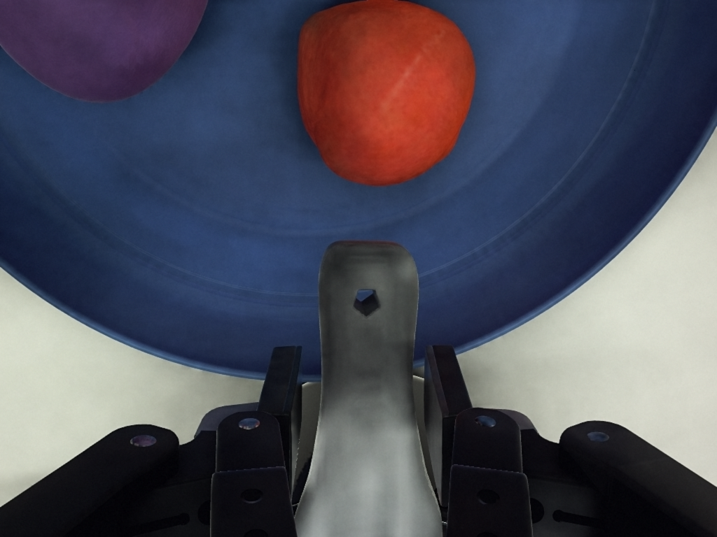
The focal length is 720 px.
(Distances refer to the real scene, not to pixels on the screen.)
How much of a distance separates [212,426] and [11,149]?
0.446 ft

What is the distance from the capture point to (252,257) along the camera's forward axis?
0.246 meters

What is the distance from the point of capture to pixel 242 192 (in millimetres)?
240

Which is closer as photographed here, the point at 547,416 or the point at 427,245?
the point at 427,245

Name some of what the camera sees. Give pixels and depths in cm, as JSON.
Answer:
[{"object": "red fruit", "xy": [398, 124], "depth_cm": 18.1}]

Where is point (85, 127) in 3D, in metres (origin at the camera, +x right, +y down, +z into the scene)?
(-0.089, -0.046, 0.234)

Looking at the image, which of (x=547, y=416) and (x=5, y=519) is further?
(x=547, y=416)

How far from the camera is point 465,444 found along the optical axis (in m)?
0.128

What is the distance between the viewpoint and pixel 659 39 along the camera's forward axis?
8.44 inches

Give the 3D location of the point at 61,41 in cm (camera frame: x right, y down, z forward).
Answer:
(-7.0, -5.3, 16.8)

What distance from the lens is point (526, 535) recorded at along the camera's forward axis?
0.099 metres

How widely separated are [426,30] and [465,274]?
0.284 ft

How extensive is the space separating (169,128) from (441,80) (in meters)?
0.096

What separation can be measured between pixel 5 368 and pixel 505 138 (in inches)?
7.94

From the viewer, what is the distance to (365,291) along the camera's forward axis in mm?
246

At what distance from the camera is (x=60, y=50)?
17.0cm

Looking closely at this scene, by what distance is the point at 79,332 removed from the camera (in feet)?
0.873
